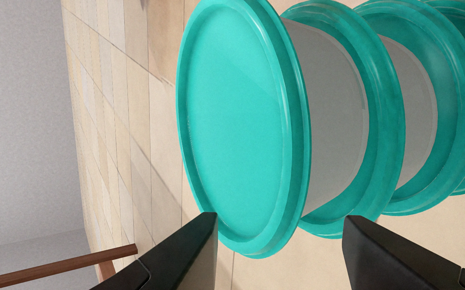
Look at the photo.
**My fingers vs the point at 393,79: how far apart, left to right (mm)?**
right 58

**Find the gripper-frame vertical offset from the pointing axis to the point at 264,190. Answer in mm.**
down 20

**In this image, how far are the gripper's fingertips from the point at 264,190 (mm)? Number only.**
77

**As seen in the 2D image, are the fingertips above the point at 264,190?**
no

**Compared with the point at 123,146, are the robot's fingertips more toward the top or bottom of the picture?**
bottom

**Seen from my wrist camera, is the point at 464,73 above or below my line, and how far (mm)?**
up 31

